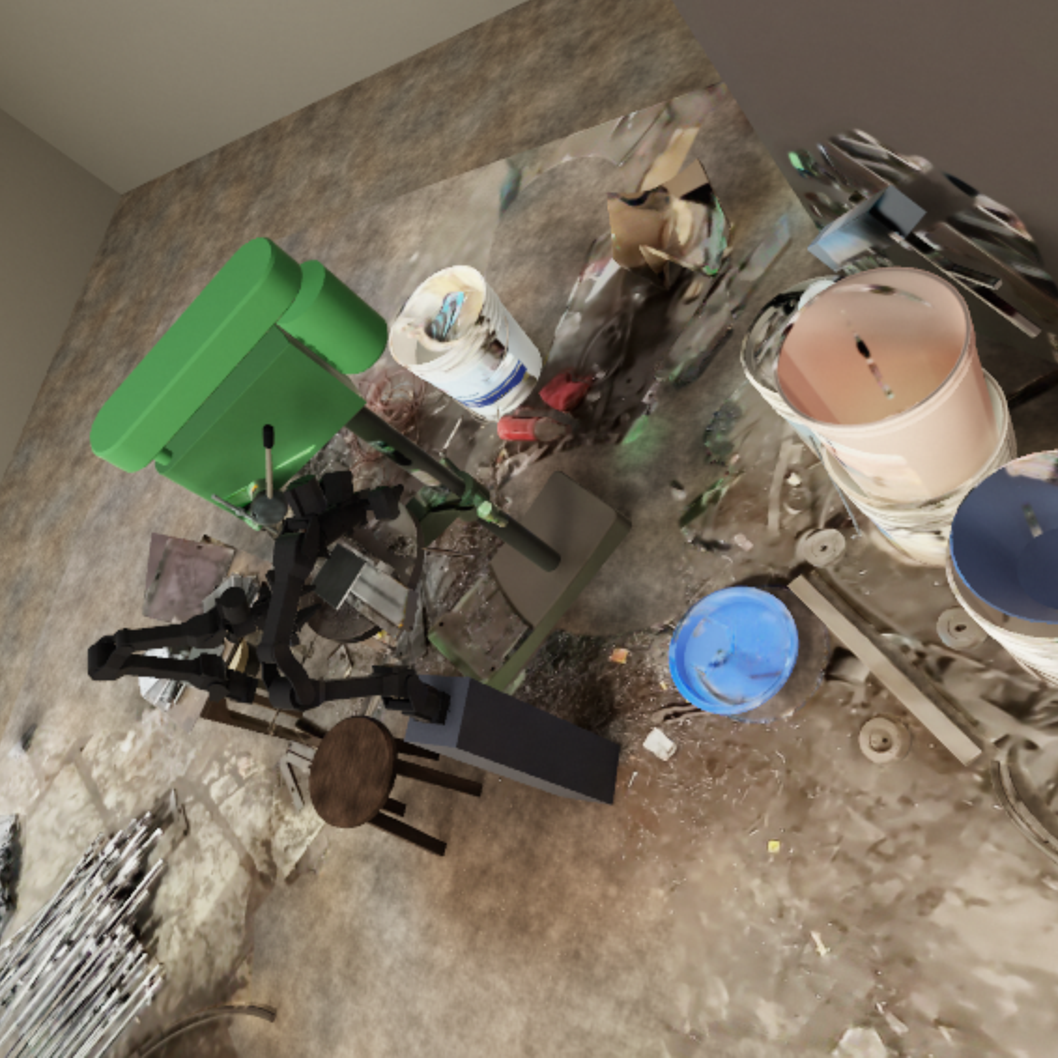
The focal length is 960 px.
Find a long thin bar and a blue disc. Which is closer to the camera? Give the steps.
Long thin bar: pixel (967, 756), depth ≈ 183.3 cm
Blue disc: pixel (713, 643), depth ≈ 223.8 cm
Comparison: 183.3 < 223.8
Closer to the camera: long thin bar
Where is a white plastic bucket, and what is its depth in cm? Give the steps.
Position in the image: (488, 343)
Edge pixels: (413, 292), (522, 401)
Apparent size = √((522 − 413)² + (401 − 292)²) = 154 px
True size ≈ 47.5 cm
Depth = focal length × true size / apparent size = 960 × 47.5 / 154 = 296.1 cm
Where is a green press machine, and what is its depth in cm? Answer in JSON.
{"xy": [314, 329], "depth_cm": 179.2}
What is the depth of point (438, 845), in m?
2.472
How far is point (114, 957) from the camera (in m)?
3.054
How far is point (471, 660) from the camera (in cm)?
260.2
